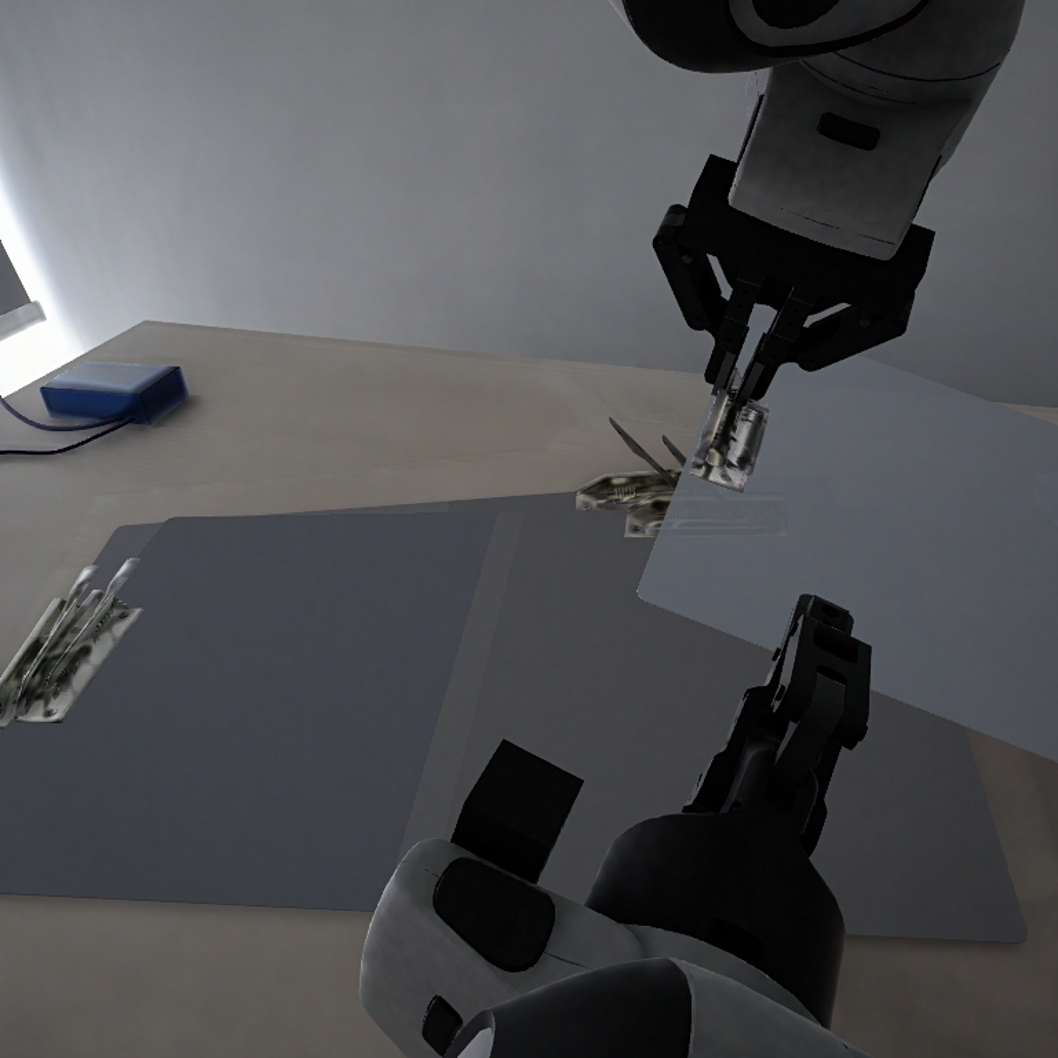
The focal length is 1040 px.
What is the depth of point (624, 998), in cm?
15.3
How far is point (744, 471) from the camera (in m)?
0.52
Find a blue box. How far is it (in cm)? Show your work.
Location: (120, 389)
Edge pixels: (38, 389), (187, 397)
Span in the image = sqrt((187 - 38)**2 + (397 - 389)**2) = 149 px
Physical span ~ 12.2 cm
Distance = focal length * physical span / span in the image = 1040 * 12.2 / 149 = 85.2 cm
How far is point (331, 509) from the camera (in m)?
0.72
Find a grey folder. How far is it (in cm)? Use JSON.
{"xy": [630, 492], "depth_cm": 68.7}
